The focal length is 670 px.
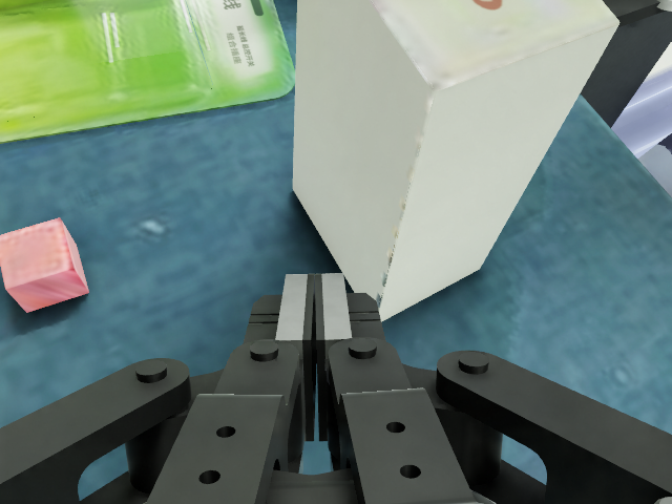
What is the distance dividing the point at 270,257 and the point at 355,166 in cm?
11.7

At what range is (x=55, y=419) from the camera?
99mm

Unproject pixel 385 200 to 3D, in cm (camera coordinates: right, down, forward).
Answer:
(2.2, -2.3, 30.3)

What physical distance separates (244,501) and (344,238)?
313 mm

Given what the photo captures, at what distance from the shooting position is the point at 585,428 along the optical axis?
0.311ft

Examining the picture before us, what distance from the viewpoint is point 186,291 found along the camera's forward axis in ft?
1.327

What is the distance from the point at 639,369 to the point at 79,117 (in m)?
0.392

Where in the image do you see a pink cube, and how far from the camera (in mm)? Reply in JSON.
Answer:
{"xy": [50, 273], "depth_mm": 367}

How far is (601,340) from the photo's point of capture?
40.8cm

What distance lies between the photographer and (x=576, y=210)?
17.72 inches

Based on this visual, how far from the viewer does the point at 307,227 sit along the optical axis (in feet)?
1.411

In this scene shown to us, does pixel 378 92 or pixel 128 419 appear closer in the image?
pixel 128 419

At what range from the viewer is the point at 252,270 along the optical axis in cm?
41.4

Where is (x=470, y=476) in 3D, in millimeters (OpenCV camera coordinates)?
(22, 37, 112)

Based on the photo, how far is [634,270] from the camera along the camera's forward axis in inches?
17.02

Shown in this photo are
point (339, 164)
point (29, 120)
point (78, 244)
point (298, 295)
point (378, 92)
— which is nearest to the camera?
point (298, 295)

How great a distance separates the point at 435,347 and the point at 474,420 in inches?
11.61

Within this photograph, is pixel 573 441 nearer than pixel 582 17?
Yes
